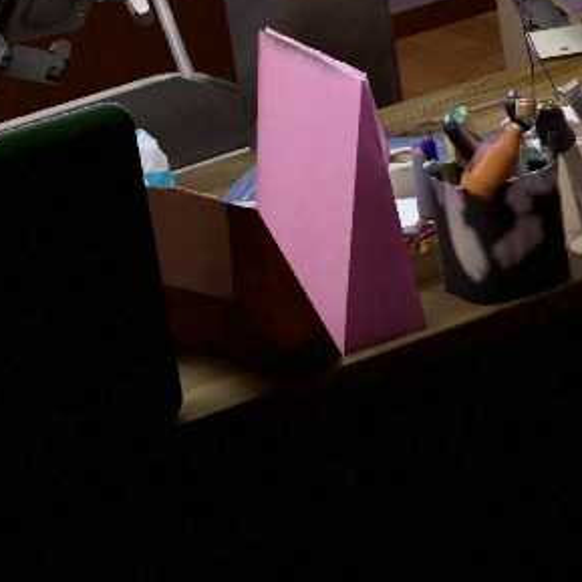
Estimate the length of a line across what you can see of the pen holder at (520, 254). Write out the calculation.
Real size ≈ 13.7 cm
Opposite edges: (485, 141), (538, 291)
Apparent size = sqrt((538 - 485)^2 + (291 - 141)^2) = 159 px
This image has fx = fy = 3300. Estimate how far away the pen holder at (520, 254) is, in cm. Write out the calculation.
Depth = focal length * real size / apparent size = 3300 * 13.7 / 159 = 284.3 cm
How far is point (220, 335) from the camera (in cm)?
266.0
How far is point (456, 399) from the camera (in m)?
2.79
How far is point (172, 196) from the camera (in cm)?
260.9
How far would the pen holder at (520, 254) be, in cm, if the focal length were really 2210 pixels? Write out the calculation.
Depth = focal length * real size / apparent size = 2210 * 13.7 / 159 = 190.4 cm
